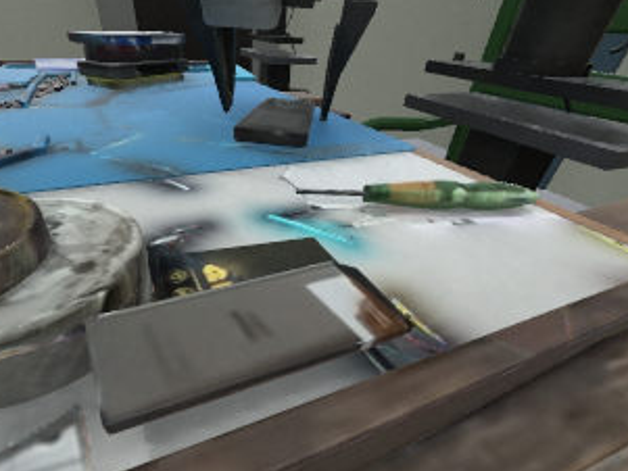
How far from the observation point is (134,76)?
1.285 feet

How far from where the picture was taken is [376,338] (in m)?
0.07

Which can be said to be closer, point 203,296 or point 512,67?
point 203,296

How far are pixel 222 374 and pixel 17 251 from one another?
0.06 metres

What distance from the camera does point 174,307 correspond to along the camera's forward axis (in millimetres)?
73

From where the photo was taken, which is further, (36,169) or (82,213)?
(36,169)

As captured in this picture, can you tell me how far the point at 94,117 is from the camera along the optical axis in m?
0.28

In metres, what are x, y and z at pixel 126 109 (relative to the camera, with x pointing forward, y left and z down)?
(0.313, 0.183, -0.114)

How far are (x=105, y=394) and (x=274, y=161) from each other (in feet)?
0.62

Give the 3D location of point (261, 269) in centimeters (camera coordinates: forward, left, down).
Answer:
(11.7, 2.1, 1.4)

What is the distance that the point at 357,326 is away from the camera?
76 mm

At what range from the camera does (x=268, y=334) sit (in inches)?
2.75

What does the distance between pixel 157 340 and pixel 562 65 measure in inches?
13.81

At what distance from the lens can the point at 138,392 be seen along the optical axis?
5.2cm

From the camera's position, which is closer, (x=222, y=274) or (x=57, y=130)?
(x=222, y=274)

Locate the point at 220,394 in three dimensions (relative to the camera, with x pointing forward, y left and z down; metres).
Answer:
(0.057, 0.019, 0.031)

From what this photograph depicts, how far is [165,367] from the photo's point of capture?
58 mm

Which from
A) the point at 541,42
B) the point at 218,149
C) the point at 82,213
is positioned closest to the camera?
the point at 82,213

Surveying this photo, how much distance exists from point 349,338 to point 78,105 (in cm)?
36.7

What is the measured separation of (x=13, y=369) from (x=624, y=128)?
42.8cm

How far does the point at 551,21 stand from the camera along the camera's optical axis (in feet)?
0.98

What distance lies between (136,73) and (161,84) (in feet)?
0.18

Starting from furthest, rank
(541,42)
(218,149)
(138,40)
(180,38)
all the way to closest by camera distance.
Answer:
(180,38) → (138,40) → (541,42) → (218,149)
